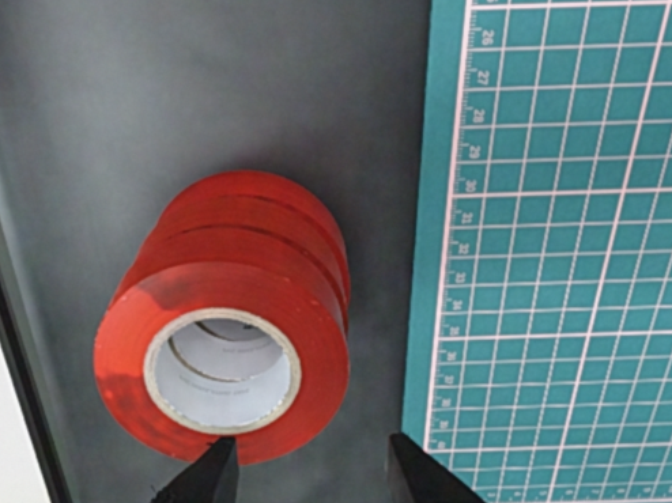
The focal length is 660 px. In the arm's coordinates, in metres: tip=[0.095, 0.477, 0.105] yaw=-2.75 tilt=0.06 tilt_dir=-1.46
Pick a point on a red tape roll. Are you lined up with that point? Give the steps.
Red tape roll: pixel (200, 268)
Spot straight below the gripper: (315, 392)
Offset right in the picture ≈ -0.026 m
Offset up in the picture ≈ 0.034 m
Picture right, in the arm's axes = (cos(yaw), sin(yaw)) = (cos(-2.75), sin(-2.75)) = (-0.924, -0.382)
Picture up, in the arm's axes = (-sin(yaw), cos(yaw)) = (0.382, -0.924)
Move = offset right * picture right + offset up * picture up = -0.026 * (-0.924, -0.382) + 0.034 * (0.382, -0.924) = (0.037, -0.021) m
Goal = tip + move = (0.095, 0.477) + (0.037, -0.021) = (0.132, 0.456) m
Length of the move = sqrt(0.037^2 + (-0.021)^2) = 0.043 m
Lined up (within 0.02 m)? 0.043 >= 0.02, so no
